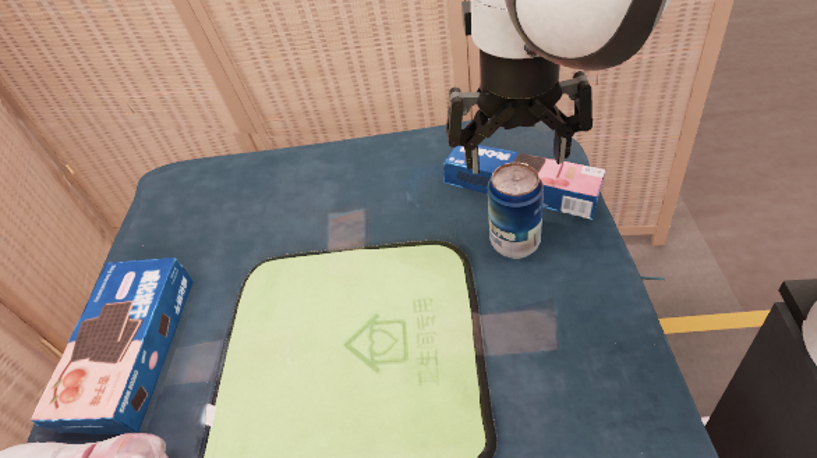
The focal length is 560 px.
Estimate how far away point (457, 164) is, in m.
0.777
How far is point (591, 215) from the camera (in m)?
0.723
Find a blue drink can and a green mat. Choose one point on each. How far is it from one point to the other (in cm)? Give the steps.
Blue drink can: pixel (516, 208), depth: about 63.5 cm
Green mat: pixel (428, 334), depth: about 64.1 cm
Gap across the image: about 17.5 cm
Depth gap = 64.1 - 63.5 = 0.6 cm
Straight-line distance = sqrt(gap across the image^2 + depth gap^2) = sqrt(17.5^2 + 0.6^2) = 17.5 cm
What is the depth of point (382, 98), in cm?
128.6
